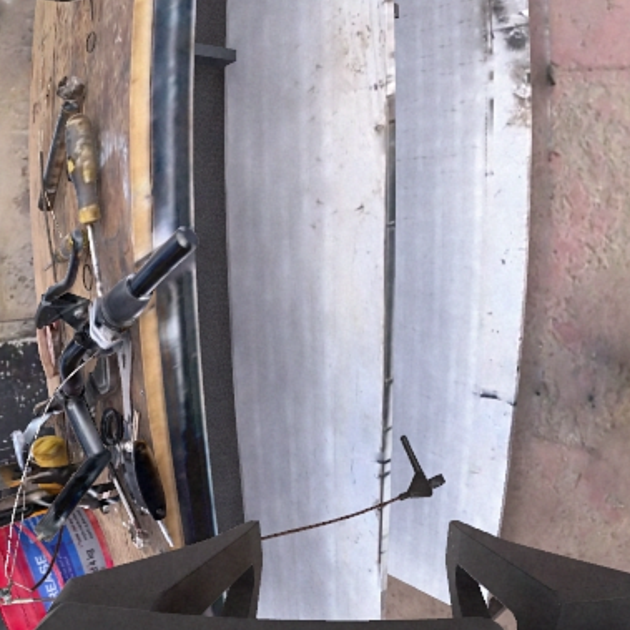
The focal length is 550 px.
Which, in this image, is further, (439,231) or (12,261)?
(439,231)

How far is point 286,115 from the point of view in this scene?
0.902m

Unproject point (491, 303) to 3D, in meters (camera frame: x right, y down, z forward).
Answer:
(0.369, -0.031, 1.127)

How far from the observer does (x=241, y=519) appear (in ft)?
4.129

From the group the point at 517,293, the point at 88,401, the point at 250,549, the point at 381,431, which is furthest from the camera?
the point at 517,293

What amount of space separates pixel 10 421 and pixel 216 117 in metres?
0.725

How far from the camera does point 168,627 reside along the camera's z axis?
6.6 centimetres

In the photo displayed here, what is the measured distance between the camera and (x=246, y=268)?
1.032 metres

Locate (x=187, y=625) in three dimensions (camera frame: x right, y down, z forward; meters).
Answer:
(-0.019, 0.042, 0.067)

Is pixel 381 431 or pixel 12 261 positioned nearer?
pixel 381 431

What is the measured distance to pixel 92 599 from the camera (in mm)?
71

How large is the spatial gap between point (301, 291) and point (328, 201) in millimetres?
160

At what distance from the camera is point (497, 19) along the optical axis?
1023 millimetres

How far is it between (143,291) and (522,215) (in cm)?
82.1

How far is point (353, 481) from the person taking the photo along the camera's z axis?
2.886ft

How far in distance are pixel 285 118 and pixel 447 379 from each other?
680mm

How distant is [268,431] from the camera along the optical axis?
104.4 cm

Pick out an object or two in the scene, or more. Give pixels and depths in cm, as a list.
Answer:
- bicycle handlebar (135, 290): 48.1 cm
- screwdriver (78, 123): 55.4 cm
